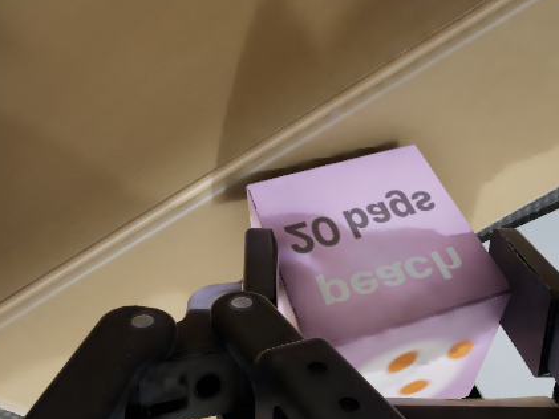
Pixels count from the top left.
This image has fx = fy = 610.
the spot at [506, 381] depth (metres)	1.289
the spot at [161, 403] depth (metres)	0.113
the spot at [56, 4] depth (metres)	0.305
